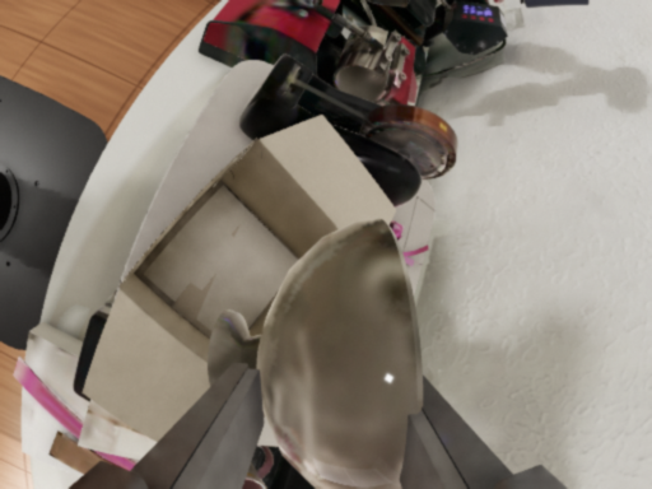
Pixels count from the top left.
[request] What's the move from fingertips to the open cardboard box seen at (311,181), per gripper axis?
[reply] I'd say 0.8 cm left, 7.8 cm up and 10.5 cm forward.
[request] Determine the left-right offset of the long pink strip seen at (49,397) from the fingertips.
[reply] Just about 34.4 cm left.
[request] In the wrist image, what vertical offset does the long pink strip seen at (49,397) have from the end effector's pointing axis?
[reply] Nudge it 15.1 cm down.
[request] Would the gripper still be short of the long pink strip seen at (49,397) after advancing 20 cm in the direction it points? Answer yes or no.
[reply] no
